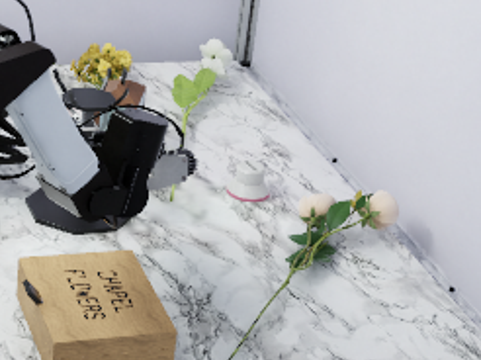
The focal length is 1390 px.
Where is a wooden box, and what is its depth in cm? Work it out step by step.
Position in the image: (65, 319)
Opposite edges: (27, 321), (163, 307)
Size in the image = sqrt((163 - 27)^2 + (321 - 307)^2) = 137 px
Actual size ≈ 16.9 cm
Distance = focal length * actual size / size in the image = 1390 * 16.9 / 137 = 171.5 cm
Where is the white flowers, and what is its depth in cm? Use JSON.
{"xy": [180, 96], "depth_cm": 240.0}
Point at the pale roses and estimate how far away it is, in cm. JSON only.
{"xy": [382, 212], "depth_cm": 203.4}
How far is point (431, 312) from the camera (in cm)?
190.2
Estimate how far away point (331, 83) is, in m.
2.371
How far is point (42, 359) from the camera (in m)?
1.669
